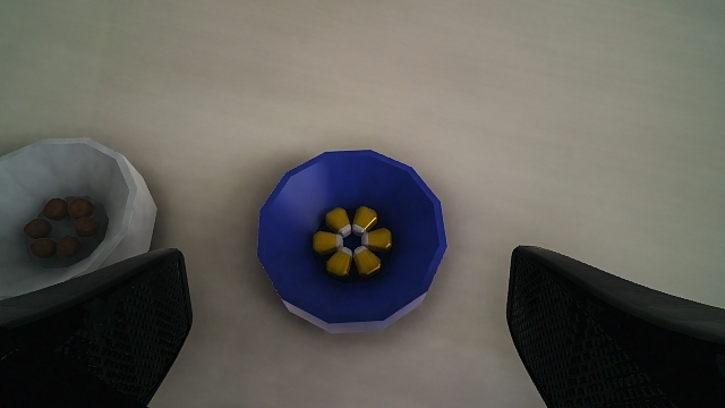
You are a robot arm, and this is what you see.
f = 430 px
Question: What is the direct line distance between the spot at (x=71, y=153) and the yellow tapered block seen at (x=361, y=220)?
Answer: Roughly 10.3 centimetres.

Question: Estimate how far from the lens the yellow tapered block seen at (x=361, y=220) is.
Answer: I'd say 14.5 centimetres.

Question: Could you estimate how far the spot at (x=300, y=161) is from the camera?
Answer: The camera is 16.7 centimetres from the spot at (x=300, y=161).

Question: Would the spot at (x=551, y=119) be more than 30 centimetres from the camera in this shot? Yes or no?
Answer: no

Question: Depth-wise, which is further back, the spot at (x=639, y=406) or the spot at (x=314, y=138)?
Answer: The farther one is the spot at (x=314, y=138).

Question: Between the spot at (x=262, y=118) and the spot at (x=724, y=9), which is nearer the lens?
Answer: That's the spot at (x=262, y=118).

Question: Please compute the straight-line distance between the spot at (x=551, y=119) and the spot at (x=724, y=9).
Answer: approx 11.9 centimetres

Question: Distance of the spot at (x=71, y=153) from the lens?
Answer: Around 14.8 centimetres.

